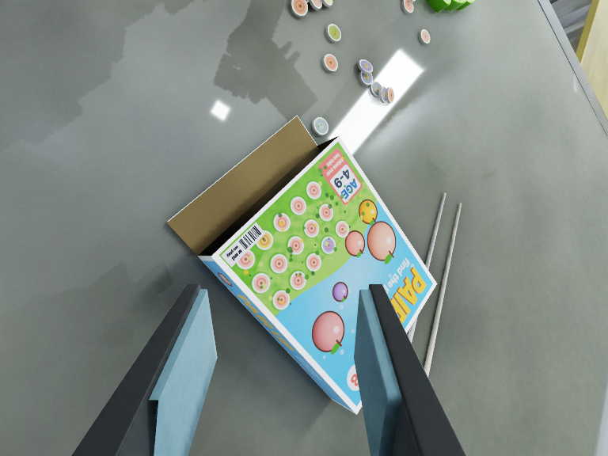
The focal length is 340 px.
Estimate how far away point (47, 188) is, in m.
0.213
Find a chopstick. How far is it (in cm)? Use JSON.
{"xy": [438, 306], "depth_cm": 39.7}
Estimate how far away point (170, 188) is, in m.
0.252
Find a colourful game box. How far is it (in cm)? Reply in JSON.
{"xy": [287, 197], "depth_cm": 26.3}
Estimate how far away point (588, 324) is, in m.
0.619
